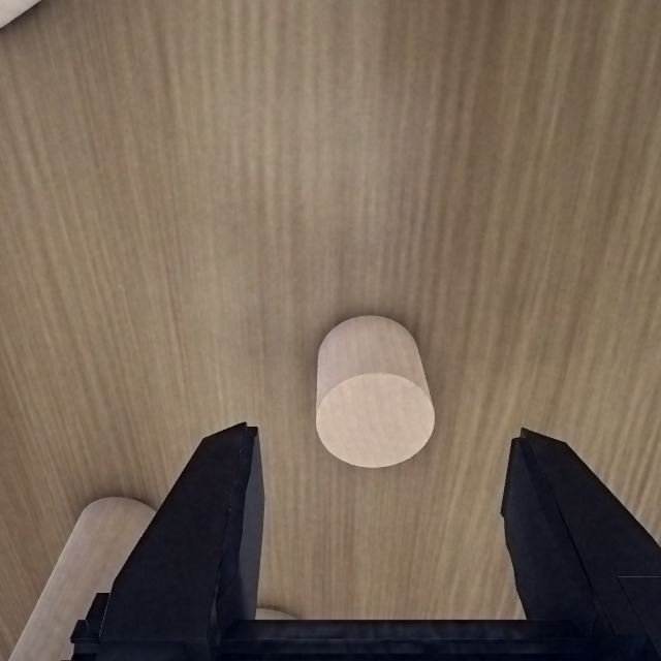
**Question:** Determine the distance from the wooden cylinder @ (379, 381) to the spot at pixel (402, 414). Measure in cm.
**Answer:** The distance is about 1.1 cm.

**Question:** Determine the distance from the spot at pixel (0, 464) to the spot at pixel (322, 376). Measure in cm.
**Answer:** The distance is about 11.7 cm.

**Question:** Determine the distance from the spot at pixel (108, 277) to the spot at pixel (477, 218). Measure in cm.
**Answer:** The distance is about 9.9 cm.

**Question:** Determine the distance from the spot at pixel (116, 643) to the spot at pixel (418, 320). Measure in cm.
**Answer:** The distance is about 10.9 cm.

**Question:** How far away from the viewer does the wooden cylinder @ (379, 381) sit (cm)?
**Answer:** Around 13.3 cm.

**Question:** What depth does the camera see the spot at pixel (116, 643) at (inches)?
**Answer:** 3.0 in.

